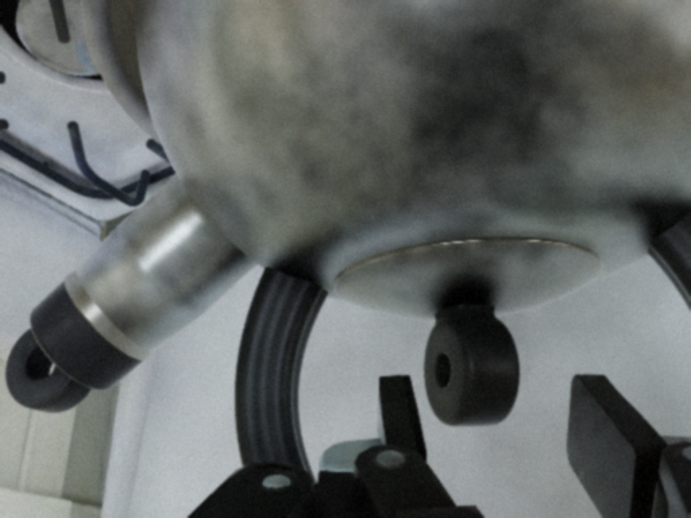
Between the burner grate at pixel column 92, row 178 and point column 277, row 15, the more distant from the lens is the burner grate at pixel column 92, row 178.
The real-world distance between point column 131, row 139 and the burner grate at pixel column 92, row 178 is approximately 6.0 centimeters.
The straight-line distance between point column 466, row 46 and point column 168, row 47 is 7.5 centimeters.
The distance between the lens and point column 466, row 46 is 14.3 centimeters.
